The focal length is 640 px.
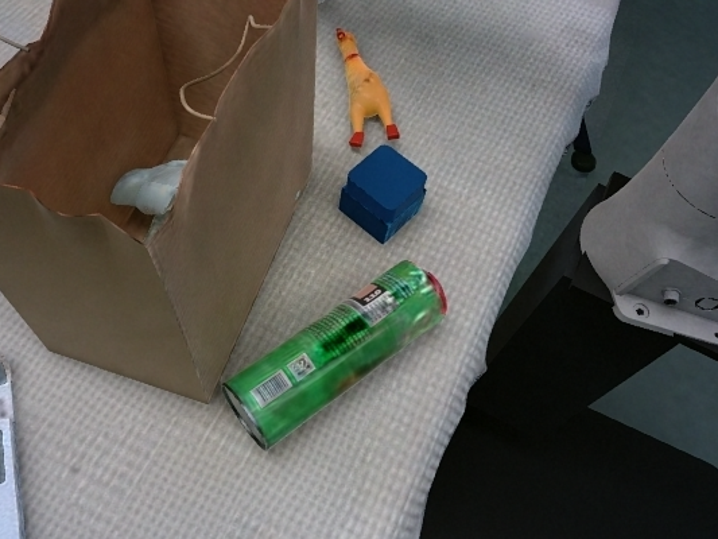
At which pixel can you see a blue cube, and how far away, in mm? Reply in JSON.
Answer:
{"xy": [377, 201], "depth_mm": 622}

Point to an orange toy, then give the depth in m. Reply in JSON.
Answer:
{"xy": [371, 99], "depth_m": 0.726}

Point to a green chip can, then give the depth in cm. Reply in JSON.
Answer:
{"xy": [356, 336], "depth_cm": 54.4}

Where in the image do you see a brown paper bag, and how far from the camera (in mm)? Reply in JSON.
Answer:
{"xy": [70, 276], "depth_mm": 407}

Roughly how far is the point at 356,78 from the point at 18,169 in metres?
0.410

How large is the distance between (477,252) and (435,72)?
262mm

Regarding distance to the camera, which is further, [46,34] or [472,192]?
[472,192]

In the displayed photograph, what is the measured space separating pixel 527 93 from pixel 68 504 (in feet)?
2.201

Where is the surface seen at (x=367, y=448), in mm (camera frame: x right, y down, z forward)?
(7, 158, 566)

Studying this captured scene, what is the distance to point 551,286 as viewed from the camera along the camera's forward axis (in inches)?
28.23

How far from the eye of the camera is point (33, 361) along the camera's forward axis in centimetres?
56.7

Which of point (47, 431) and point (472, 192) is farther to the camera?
point (472, 192)

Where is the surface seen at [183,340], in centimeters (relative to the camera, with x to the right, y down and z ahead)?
(-12.0, 4.8, 43.5)

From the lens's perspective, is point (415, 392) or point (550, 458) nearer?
point (415, 392)

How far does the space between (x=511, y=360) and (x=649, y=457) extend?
50.6 cm

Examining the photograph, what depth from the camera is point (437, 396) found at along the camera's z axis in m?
0.596

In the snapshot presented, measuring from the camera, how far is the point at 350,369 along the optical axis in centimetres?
54.1

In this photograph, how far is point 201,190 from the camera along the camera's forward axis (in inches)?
15.15

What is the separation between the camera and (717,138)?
507mm

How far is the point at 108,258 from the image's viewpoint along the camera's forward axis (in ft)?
1.201

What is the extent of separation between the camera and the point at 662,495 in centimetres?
115.7
